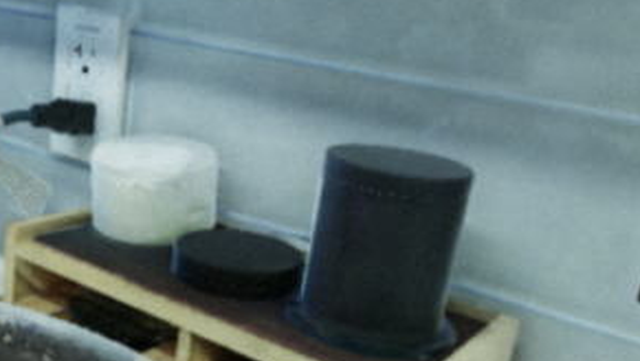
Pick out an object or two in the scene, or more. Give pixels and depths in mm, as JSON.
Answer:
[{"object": "black round cap", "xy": [269, 276], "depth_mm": 391}, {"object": "dark cable", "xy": [78, 113], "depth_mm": 537}, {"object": "short white cylinder", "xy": [150, 210], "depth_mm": 440}, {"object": "black cylinder", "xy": [401, 232], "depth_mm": 345}]

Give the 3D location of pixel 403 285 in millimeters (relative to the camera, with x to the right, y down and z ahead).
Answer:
(36, 46, 351)

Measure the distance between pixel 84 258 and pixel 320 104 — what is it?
164 millimetres

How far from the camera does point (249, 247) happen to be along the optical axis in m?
0.42

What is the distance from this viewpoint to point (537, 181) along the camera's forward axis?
1.366 ft

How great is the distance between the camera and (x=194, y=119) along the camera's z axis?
0.52m

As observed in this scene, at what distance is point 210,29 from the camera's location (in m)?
0.50

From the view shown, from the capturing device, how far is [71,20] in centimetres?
55.4

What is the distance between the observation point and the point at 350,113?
462 mm

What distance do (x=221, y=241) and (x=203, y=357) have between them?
0.07m

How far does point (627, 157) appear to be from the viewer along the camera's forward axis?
1.296 feet

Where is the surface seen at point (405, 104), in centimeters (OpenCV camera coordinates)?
(4.6, -4.1, 44.6)

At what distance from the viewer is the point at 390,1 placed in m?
0.44

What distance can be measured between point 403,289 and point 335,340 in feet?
0.12
